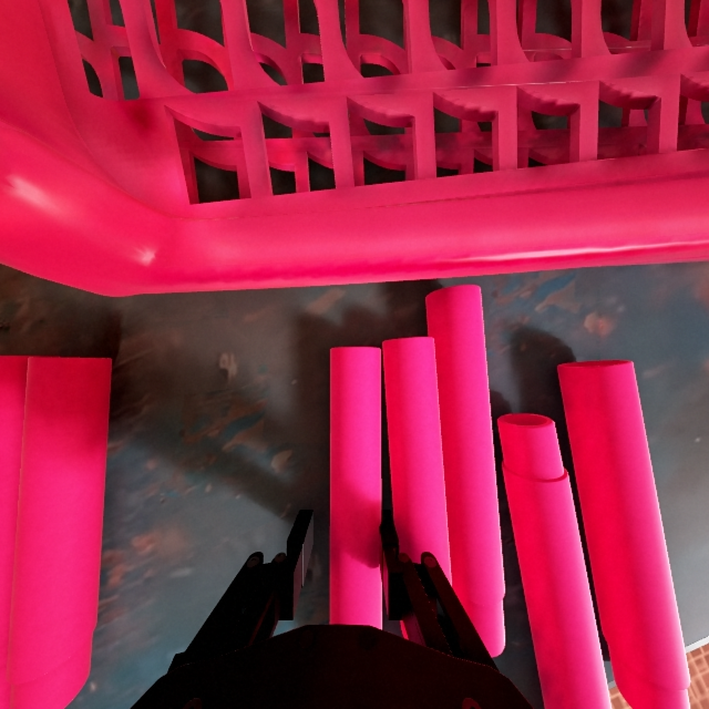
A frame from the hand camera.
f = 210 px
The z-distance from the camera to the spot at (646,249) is 3.0 in.
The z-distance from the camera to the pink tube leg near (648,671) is 3.7 in.
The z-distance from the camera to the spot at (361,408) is 3.8 in.
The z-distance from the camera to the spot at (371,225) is 2.9 in.
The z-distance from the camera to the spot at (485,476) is 3.7 in.
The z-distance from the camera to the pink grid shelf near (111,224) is 2.4 in.
